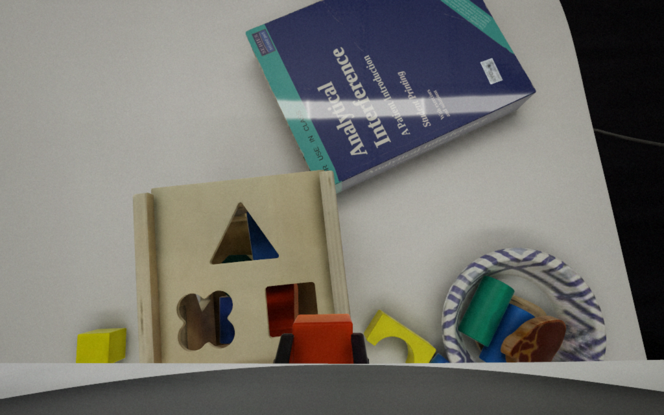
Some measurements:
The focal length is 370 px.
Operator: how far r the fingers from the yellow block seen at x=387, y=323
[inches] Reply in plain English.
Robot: Close to 7.0 in.
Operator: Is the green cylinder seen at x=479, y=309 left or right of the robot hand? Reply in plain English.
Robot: It's right for the green cylinder seen at x=479, y=309.
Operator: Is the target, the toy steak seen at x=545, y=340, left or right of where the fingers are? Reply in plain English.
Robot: Looks like right.
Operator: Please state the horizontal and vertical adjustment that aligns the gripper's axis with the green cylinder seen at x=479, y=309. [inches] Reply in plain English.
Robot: The alignment correction needed for the green cylinder seen at x=479, y=309 in the gripper frame is 5.6 in to the right and 2.1 in down.
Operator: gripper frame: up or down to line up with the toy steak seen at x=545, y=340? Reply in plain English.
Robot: In the gripper's frame, pointing straight at the toy steak seen at x=545, y=340 requires the gripper to move down.
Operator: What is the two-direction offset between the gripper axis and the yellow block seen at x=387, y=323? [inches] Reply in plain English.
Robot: Move the gripper 2.3 in to the right and 2.6 in down.
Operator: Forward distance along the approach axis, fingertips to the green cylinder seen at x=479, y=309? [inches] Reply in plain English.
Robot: The green cylinder seen at x=479, y=309 is 6.1 in ahead.
